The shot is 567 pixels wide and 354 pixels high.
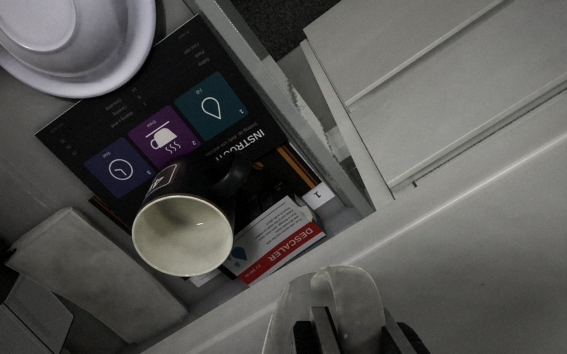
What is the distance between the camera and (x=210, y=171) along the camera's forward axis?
426mm

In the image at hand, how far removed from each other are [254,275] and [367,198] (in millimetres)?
159

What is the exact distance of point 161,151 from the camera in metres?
0.451

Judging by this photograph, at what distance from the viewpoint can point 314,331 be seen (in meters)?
0.145

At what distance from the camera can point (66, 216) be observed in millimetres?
466

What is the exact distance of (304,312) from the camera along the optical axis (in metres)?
0.196

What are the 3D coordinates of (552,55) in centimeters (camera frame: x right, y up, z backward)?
(20.4, 9.2, -33.1)

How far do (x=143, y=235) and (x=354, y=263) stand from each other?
8.48 inches

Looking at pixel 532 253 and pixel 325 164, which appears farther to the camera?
pixel 325 164

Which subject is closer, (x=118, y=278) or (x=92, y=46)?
(x=92, y=46)

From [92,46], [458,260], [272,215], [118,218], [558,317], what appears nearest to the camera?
[458,260]

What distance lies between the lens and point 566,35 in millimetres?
339

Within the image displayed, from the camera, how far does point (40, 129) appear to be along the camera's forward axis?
443 millimetres

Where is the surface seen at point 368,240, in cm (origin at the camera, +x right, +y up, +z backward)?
(5.8, -4.3, -29.7)

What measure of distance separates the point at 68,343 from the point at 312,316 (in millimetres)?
552

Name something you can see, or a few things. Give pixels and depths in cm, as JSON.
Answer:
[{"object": "black mug", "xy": [191, 224], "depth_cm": 47.7}]

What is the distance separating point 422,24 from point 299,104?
0.769ft

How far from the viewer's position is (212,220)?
0.477m
